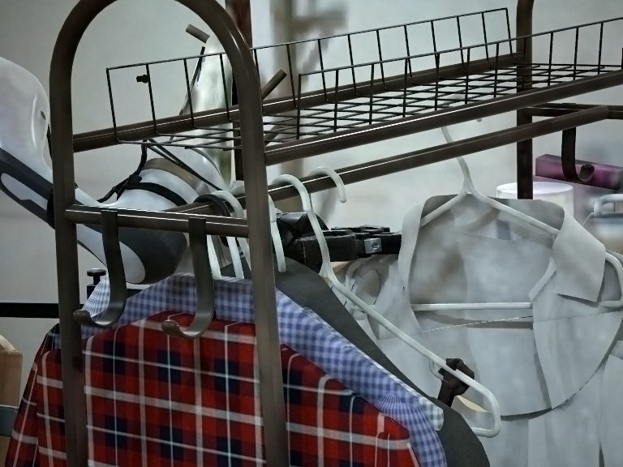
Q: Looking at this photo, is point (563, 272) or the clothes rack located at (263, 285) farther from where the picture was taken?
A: point (563, 272)
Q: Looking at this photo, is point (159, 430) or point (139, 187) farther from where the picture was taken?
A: point (139, 187)
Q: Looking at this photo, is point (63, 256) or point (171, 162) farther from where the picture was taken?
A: point (171, 162)
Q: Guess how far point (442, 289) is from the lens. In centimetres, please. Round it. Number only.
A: 229
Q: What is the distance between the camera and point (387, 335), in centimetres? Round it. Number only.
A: 229
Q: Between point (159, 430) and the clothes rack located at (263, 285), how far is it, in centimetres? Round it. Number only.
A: 23
